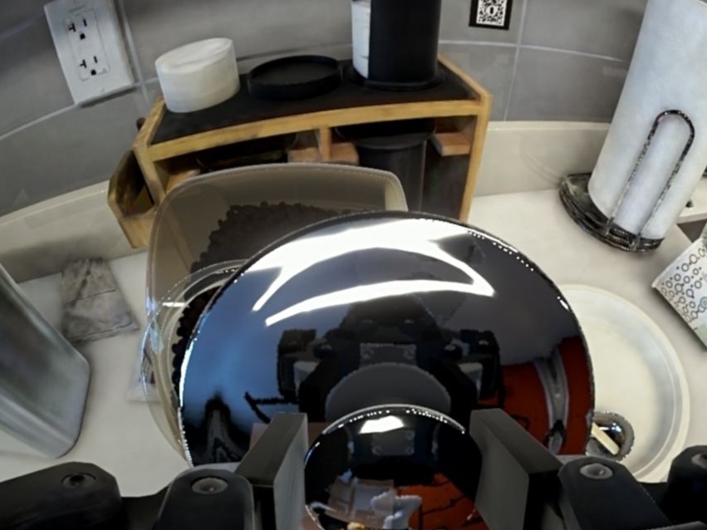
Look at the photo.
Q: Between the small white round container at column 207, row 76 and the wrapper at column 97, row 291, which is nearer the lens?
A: the small white round container
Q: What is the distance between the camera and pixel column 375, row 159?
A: 12.0 inches
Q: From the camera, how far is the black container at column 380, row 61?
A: 10.3 inches
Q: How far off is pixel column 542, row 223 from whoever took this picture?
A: 18.1 inches
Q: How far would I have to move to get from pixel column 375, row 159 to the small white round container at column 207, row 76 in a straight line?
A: 5.8 inches
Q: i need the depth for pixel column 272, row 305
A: 3.9 inches
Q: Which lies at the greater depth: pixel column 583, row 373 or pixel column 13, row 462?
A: pixel column 13, row 462
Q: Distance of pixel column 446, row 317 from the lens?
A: 3.8 inches
